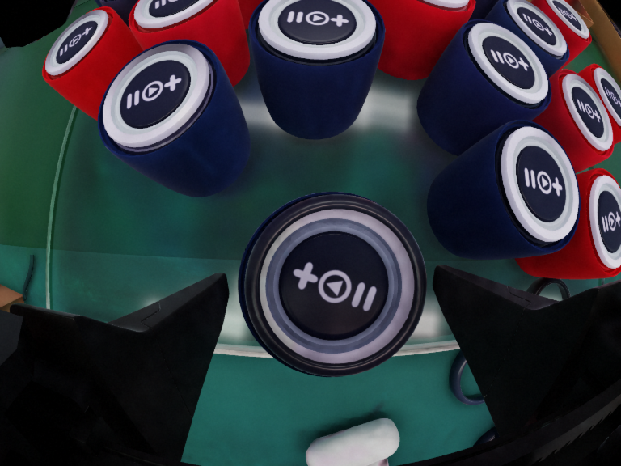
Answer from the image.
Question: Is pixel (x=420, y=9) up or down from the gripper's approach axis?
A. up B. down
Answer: A

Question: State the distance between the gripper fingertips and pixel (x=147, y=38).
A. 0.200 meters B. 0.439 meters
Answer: A

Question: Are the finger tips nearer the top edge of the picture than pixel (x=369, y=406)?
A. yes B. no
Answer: A

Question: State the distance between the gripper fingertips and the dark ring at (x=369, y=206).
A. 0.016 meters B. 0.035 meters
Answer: B

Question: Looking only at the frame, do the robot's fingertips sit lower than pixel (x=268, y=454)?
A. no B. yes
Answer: A

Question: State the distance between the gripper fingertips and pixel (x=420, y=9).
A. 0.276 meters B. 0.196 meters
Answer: B

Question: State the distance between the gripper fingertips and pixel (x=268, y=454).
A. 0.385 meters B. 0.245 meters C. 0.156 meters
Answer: B

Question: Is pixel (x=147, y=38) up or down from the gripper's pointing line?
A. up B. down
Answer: A

